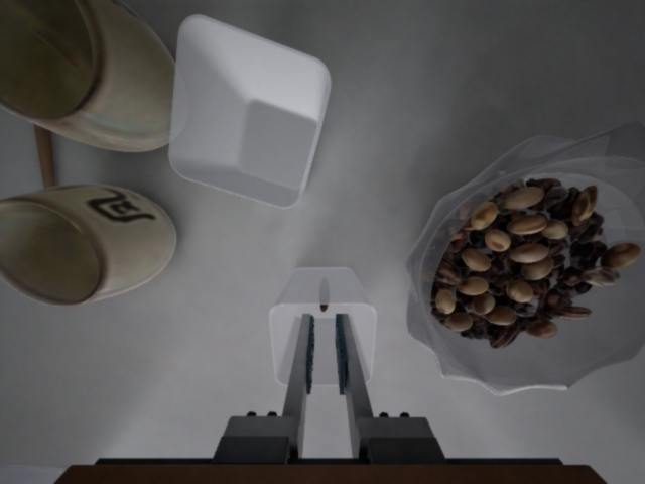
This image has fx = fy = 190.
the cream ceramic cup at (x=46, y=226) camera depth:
5.2 inches.
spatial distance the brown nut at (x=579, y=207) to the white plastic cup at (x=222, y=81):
9.1 inches.
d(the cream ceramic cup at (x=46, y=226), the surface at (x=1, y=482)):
17.4 inches.
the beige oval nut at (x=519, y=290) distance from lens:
5.5 inches.
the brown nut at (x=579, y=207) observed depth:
4.9 inches.
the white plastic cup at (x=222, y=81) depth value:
4.2 inches.
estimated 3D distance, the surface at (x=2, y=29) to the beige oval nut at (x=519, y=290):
13.1 inches.
